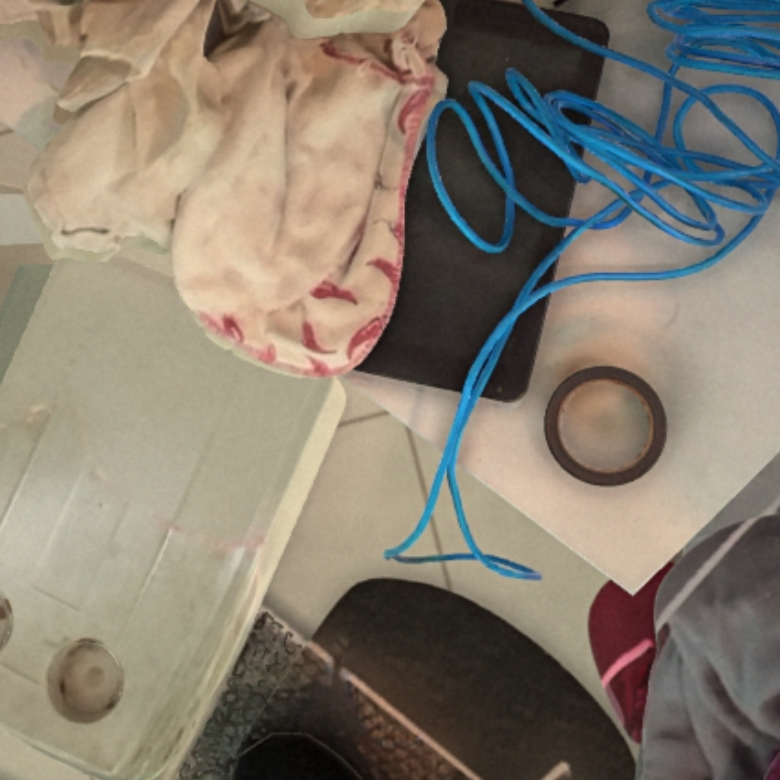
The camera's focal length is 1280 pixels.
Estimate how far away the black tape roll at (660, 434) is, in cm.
56.7
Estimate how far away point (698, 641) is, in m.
0.799
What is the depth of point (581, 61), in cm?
61.0
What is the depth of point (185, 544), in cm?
110.9
